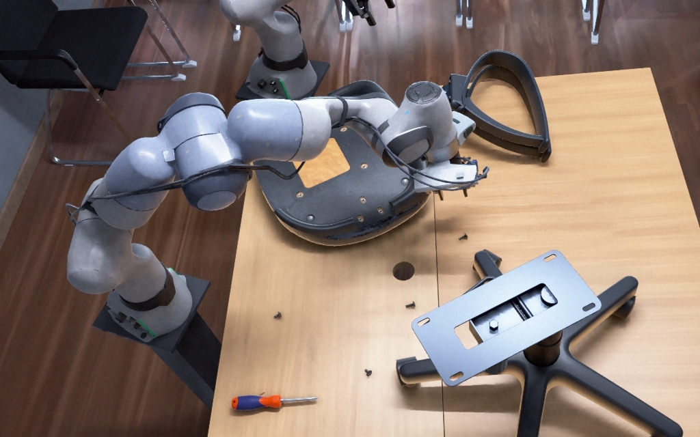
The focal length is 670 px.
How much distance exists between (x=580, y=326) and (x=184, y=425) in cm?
145.5

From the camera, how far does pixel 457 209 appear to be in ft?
5.50

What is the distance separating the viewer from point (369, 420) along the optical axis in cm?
141.0

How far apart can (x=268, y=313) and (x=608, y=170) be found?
903 millimetres

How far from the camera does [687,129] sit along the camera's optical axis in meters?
2.63

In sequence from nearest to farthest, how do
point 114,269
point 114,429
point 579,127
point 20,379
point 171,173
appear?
point 171,173
point 114,269
point 579,127
point 114,429
point 20,379

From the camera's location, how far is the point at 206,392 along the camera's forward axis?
6.463ft

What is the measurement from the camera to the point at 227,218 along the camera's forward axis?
2.73 metres

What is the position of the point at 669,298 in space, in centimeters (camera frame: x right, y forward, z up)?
(69.2, 146.0, -17.4)

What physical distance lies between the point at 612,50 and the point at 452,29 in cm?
71.8

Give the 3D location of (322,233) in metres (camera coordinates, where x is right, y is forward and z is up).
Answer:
(-0.066, 1.615, -0.035)

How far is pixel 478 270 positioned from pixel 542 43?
6.114 ft

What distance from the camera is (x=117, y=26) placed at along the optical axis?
9.201ft

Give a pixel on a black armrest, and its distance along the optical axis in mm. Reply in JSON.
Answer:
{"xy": [522, 69], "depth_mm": 1784}

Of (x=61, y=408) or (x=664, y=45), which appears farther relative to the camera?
(x=664, y=45)

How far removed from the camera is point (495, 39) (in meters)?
3.07

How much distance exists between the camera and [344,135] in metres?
1.76

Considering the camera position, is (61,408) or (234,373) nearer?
(234,373)
